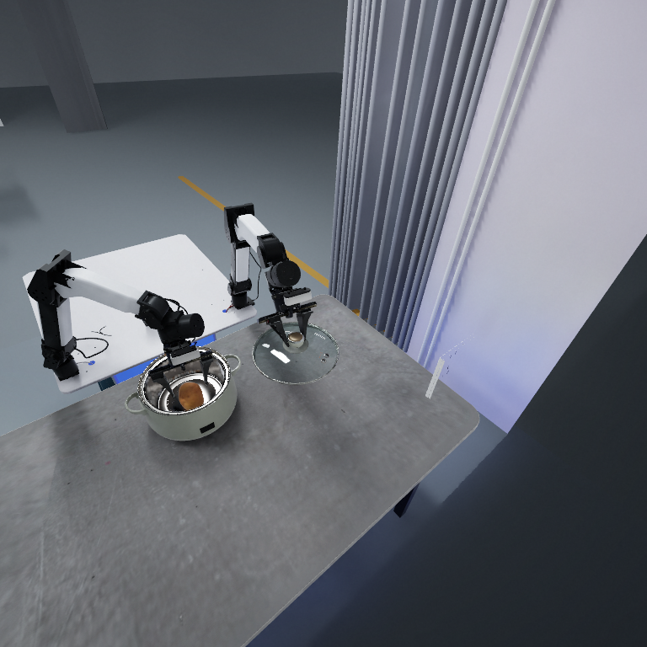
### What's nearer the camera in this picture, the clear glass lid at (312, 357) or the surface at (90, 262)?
the clear glass lid at (312, 357)

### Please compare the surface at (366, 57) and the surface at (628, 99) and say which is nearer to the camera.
the surface at (628, 99)

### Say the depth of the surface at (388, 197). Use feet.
6.2ft

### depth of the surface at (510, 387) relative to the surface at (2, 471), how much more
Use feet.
2.9ft

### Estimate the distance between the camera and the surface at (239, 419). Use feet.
3.4ft

